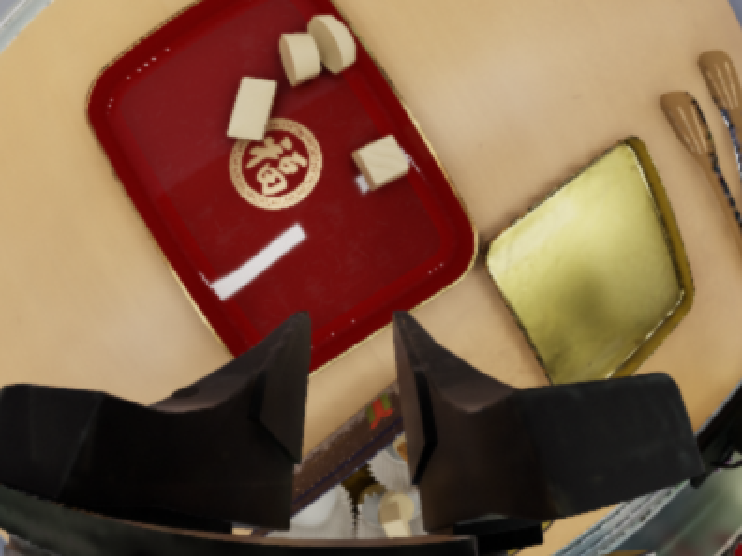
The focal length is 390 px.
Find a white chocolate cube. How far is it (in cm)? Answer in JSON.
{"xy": [394, 165], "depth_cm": 21.2}
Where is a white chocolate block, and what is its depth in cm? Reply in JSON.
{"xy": [246, 103], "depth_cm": 19.1}
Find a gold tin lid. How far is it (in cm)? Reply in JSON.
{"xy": [594, 300], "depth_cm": 27.7}
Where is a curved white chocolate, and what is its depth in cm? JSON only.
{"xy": [332, 45], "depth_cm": 18.5}
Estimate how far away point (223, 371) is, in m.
0.09
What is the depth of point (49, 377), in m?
0.22
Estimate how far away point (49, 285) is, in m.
0.21
